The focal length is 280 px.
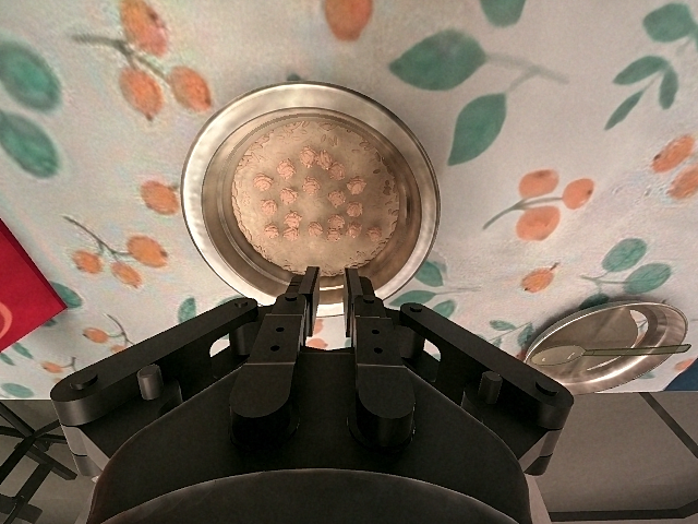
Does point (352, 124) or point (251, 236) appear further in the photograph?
point (251, 236)

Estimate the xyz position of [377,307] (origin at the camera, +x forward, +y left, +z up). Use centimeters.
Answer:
(11.1, -1.1, -1.8)

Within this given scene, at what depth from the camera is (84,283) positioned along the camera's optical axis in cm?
21.9

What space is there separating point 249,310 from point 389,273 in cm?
9.7

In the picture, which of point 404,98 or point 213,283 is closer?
point 404,98

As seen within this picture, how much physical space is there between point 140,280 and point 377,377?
22.9 cm

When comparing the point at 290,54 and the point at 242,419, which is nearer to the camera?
the point at 242,419

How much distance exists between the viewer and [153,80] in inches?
5.68

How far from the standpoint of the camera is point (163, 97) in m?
0.149

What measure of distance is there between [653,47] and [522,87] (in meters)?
0.062

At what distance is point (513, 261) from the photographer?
0.708 feet

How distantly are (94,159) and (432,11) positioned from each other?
201 mm

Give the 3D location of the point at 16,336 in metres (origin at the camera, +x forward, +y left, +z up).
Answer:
(0.202, 0.239, -0.054)

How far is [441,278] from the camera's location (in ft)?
0.737

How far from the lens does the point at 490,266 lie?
21.8cm

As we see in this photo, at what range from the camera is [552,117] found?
0.518ft

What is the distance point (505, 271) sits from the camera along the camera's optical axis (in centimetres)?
22.1
